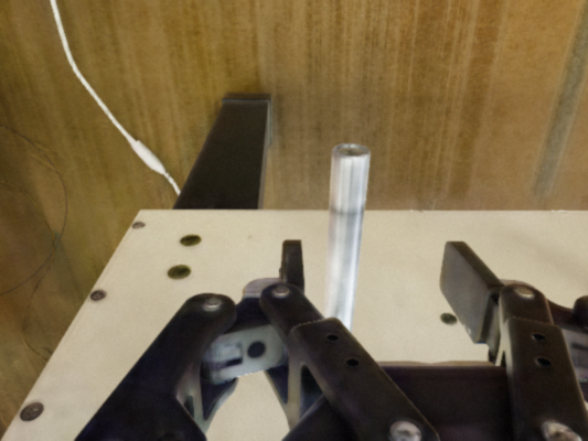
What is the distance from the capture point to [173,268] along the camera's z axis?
0.393 metres

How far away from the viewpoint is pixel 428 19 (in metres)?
0.897

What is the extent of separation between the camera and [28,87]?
97.6 cm

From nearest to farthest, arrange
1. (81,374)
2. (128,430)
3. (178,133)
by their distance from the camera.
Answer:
(128,430) < (81,374) < (178,133)

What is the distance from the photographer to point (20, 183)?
1.101 metres

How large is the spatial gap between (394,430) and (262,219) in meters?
0.405

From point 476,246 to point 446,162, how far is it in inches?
27.24

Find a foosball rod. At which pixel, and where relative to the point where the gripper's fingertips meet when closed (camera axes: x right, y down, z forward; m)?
(353, 183), offset (-0.006, -0.030, 0.004)

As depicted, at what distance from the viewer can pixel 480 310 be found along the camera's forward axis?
13.4 centimetres

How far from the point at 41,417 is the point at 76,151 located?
3.001 ft

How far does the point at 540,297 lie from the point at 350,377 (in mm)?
68

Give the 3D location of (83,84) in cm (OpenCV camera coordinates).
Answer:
(-46.9, -30.4, 97.1)

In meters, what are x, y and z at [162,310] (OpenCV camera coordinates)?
(-0.106, 0.073, 0.351)

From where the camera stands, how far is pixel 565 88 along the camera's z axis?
0.972 metres

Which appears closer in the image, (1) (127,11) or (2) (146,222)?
(2) (146,222)

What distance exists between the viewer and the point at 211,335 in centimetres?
10.5

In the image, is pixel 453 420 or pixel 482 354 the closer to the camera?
pixel 453 420

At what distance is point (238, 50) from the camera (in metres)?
0.932
